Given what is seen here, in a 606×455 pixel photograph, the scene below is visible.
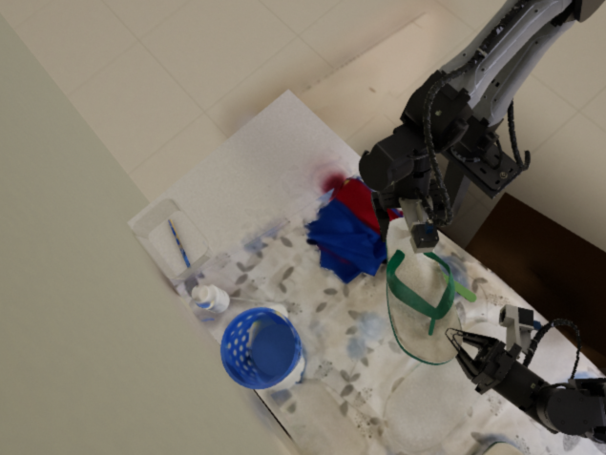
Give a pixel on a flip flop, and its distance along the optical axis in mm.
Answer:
(407, 303), 768 mm

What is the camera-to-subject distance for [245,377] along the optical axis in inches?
34.26

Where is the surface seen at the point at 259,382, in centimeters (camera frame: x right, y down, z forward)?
(-7.7, 27.3, 86.4)

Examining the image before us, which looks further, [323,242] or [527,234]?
[527,234]

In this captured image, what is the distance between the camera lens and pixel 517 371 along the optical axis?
0.714m

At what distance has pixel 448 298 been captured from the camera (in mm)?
763

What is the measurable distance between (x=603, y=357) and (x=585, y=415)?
54.0 centimetres

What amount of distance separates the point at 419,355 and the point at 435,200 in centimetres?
24.3

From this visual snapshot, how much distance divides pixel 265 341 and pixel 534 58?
663 mm

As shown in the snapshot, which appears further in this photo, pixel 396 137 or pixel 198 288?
pixel 198 288

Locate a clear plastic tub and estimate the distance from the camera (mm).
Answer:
(150, 217), 1012 mm

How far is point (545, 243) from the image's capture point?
114.6 cm

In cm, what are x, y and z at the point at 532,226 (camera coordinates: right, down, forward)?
(55.0, -0.2, 116.3)

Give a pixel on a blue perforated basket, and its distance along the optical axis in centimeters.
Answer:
(260, 339), 93.8 centimeters

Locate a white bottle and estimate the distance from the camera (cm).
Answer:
[209,296], 88.3 cm

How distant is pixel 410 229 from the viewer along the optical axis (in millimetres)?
746

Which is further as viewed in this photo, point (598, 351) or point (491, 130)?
point (598, 351)

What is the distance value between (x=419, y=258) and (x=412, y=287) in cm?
5.7

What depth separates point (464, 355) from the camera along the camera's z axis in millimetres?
739

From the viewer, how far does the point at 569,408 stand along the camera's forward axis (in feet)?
2.049

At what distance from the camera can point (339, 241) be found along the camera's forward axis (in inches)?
37.54
